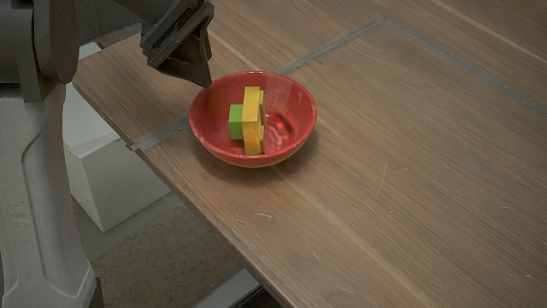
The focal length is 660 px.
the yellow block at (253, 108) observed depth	32.1 inches.
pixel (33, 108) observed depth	17.4 inches.
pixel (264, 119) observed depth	33.6 inches.
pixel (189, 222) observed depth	73.7 inches.
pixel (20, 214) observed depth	18.9 inches.
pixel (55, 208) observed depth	19.3 inches.
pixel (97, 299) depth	22.5 inches.
